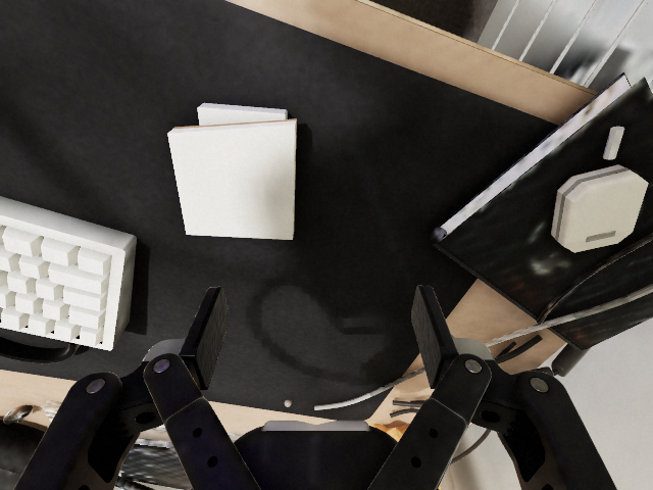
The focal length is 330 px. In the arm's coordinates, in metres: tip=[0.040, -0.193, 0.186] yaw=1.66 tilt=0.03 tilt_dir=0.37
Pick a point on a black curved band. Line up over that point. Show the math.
Black curved band: pixel (18, 352)
Going straight down, the gripper lands at: (321, 191)
Gap right in the picture ≈ -0.302 m
Gap up in the picture ≈ -0.171 m
Picture right, in the arm's axes = (cos(yaw), sin(yaw)) = (cos(1.66), sin(1.66)) = (-0.089, 0.996)
Picture up, in the arm's axes = (-sin(yaw), cos(yaw)) = (-0.996, -0.089)
Move = gap right × picture right + gap up × picture up = -0.302 × (-0.089, 0.996) + (-0.171) × (-0.996, -0.089) = (0.197, -0.286) m
New position = tip + move = (0.040, -0.193) + (0.197, -0.286) = (0.237, -0.479) m
Length of the move = √(0.197² + (-0.286)²) = 0.347 m
Lined up already (within 0.02 m)? 0.347 ≥ 0.02, so no
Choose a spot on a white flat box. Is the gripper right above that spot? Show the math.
White flat box: pixel (221, 160)
Going straight down, the gripper lands at: (321, 191)
Gap right in the picture ≈ -0.059 m
Gap up in the picture ≈ 0.032 m
Picture right, in the arm's axes = (cos(yaw), sin(yaw)) = (cos(1.66), sin(1.66)) = (-0.089, 0.996)
Picture up, in the arm's axes = (-sin(yaw), cos(yaw)) = (-0.996, -0.089)
Move = gap right × picture right + gap up × picture up = -0.059 × (-0.089, 0.996) + 0.032 × (-0.996, -0.089) = (-0.027, -0.062) m
New position = tip + move = (0.040, -0.193) + (-0.027, -0.062) = (0.013, -0.255) m
Length of the move = √((-0.027)² + (-0.062)²) = 0.068 m
Lined up (within 0.02 m)? 0.068 ≥ 0.02, so no
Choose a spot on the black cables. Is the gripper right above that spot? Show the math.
Black cables: pixel (504, 359)
Going straight down, the gripper lands at: (321, 191)
Gap right in the picture ≈ 0.188 m
Gap up in the picture ≈ -0.187 m
Picture right, in the arm's axes = (cos(yaw), sin(yaw)) = (cos(1.66), sin(1.66)) = (-0.089, 0.996)
Picture up, in the arm's axes = (-sin(yaw), cos(yaw)) = (-0.996, -0.089)
Move = gap right × picture right + gap up × picture up = 0.188 × (-0.089, 0.996) + (-0.187) × (-0.996, -0.089) = (0.170, 0.204) m
New position = tip + move = (0.040, -0.193) + (0.170, 0.204) = (0.210, 0.011) m
Length of the move = √(0.170² + 0.204²) = 0.266 m
Lined up (within 0.02 m)? 0.266 ≥ 0.02, so no
